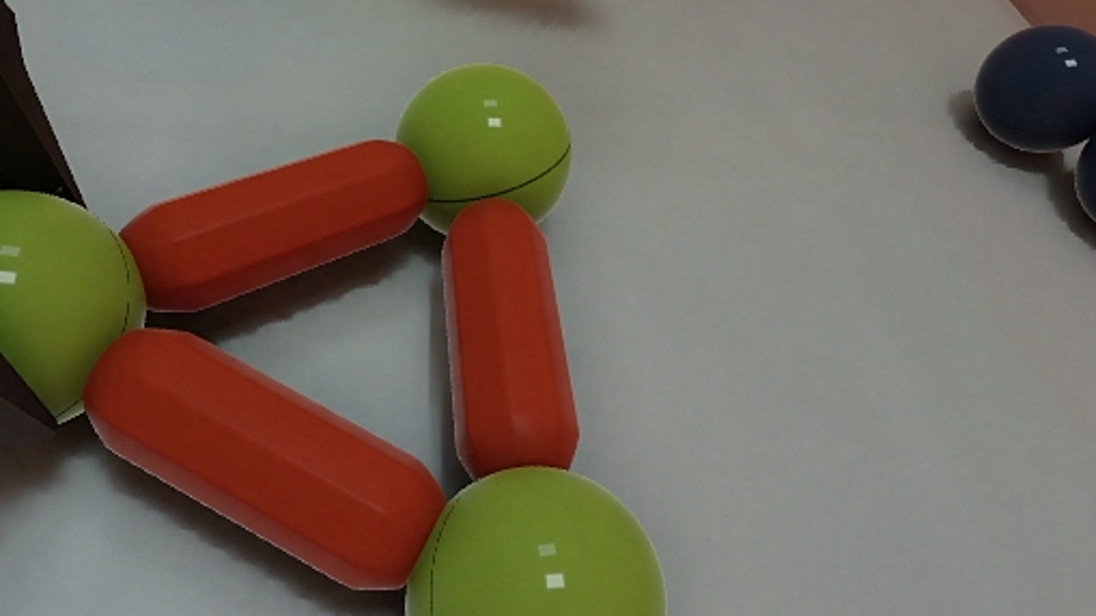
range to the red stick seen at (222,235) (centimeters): 14
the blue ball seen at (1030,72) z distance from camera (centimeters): 23
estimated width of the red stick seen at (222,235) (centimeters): 2
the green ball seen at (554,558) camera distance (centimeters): 10
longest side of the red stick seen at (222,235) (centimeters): 5
